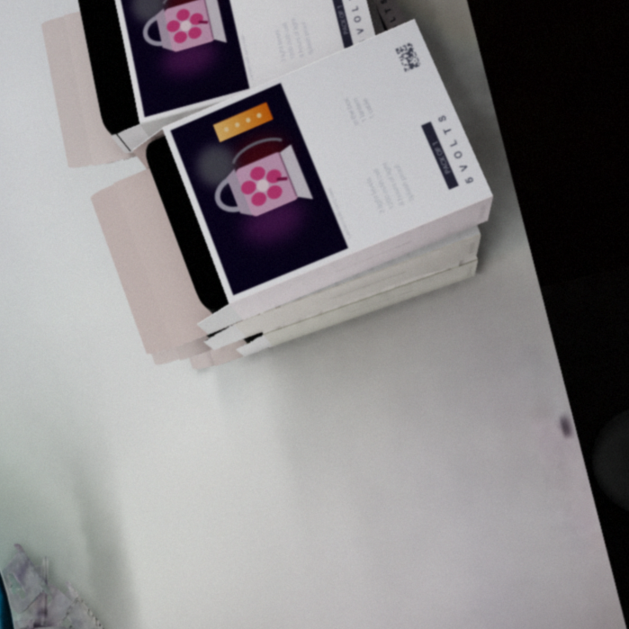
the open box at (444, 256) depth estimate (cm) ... 65.2
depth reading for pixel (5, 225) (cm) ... 82.5
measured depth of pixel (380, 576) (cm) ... 74.1
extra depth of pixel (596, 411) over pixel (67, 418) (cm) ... 46.3
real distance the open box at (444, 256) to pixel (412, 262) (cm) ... 2.6
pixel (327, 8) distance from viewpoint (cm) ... 66.9
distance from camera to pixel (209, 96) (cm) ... 66.6
